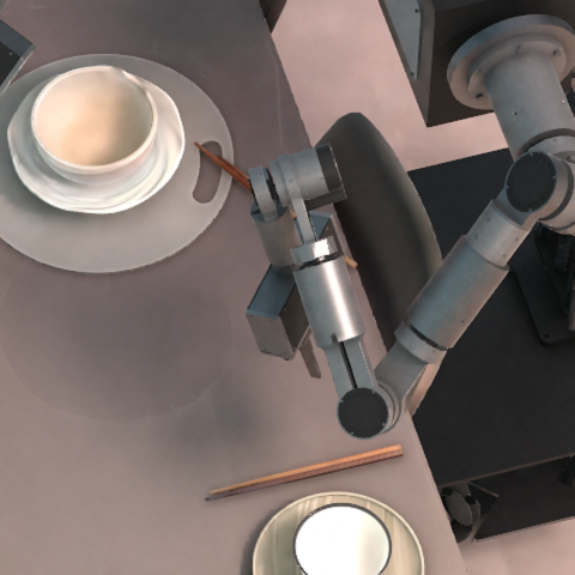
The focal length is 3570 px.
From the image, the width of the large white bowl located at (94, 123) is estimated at 0.16 m.
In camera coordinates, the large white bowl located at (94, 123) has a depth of 4.55 m.
